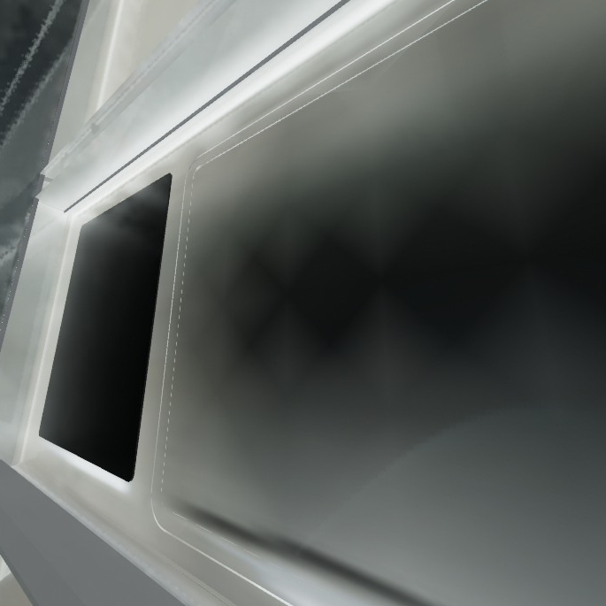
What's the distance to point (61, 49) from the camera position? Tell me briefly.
The camera is separated from point (61, 49) by 0.211 m.

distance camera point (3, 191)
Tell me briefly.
Point (3, 191) is at a depth of 0.181 m.

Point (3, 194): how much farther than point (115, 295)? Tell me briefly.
The front-to-back separation from point (115, 295) back to point (3, 194) is 0.031 m.

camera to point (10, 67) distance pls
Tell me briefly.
Looking through the camera, point (10, 67) is about 0.184 m away.

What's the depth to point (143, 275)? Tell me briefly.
Along the camera's viewing axis, point (143, 275) is 0.137 m out.

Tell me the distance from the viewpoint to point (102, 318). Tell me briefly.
In this image, the depth of point (102, 318) is roughly 0.155 m.

